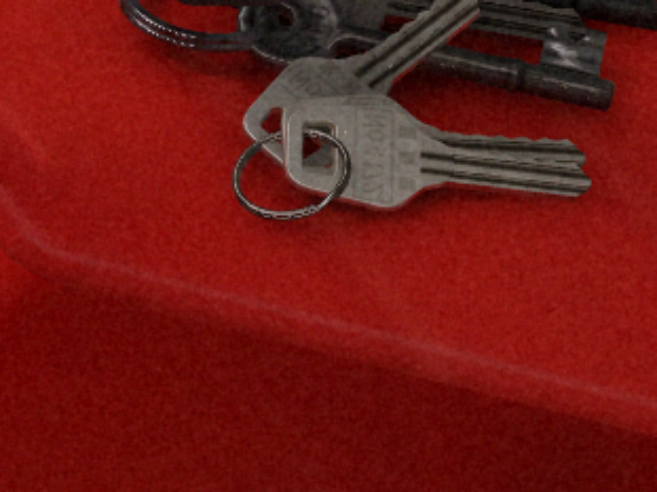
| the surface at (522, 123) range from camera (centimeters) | 70.1 |
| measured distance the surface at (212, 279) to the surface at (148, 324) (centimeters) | 1.3 |
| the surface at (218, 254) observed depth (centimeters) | 66.9 |
